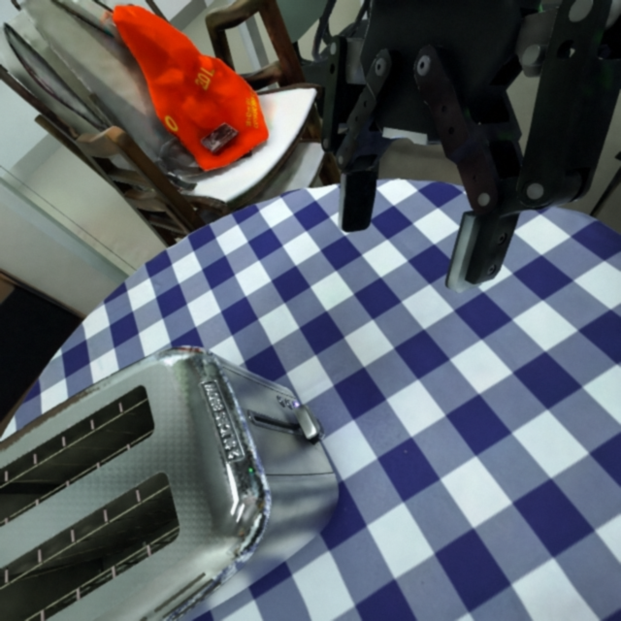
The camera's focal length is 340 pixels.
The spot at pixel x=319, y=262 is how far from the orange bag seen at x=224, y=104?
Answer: 72.7 cm
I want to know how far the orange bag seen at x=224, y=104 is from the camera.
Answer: 93.1 cm
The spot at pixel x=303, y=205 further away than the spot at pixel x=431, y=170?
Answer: no
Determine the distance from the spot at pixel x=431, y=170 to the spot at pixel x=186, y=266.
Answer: 129.8 cm
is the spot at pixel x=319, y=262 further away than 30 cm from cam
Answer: yes
